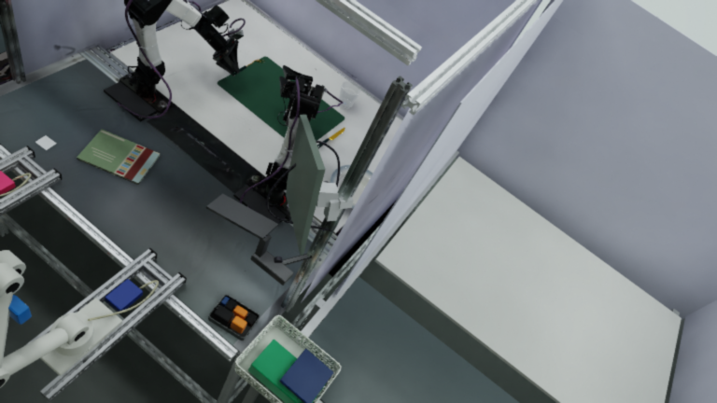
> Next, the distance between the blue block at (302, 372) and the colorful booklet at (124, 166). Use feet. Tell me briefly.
Roughly 2.9 feet in a straight line.
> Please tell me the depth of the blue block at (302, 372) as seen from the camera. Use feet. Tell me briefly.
Roughly 4.9 feet from the viewpoint.
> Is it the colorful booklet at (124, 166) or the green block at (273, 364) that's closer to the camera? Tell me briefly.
The green block, it seems.
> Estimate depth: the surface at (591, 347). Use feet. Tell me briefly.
Somewhere near 6.4 feet.
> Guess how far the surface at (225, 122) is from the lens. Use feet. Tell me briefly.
It's roughly 6.7 feet from the lens.
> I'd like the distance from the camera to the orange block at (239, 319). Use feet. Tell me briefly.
About 5.1 feet from the camera.
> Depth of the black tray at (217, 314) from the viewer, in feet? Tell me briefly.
It's about 5.1 feet away.
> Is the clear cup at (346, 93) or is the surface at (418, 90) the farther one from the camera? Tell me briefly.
It would be the clear cup at (346, 93).
